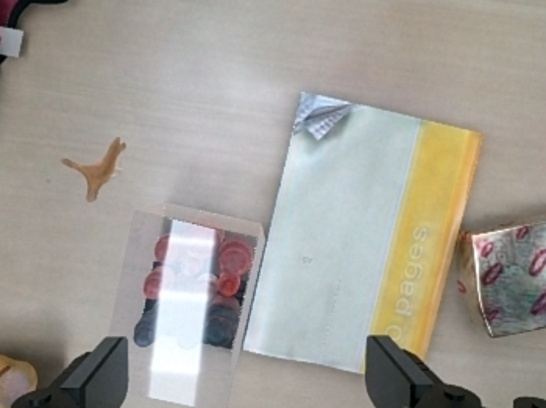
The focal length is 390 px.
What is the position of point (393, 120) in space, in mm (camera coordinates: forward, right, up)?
(309, 93, 66)

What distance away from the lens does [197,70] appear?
30.4 centimetres

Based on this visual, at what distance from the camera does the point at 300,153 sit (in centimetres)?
30.5

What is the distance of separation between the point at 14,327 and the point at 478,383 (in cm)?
38.6

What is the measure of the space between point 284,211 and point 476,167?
160 mm

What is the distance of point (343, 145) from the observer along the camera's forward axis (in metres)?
0.307

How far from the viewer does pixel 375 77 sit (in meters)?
0.312

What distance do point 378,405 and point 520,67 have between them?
304mm

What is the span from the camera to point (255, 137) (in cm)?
31.0

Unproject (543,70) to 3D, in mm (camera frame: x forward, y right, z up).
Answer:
(320, 214, 107)

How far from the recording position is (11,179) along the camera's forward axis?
0.300 metres

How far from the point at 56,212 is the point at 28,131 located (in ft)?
0.220

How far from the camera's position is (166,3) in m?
0.299

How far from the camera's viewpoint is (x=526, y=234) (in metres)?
0.297
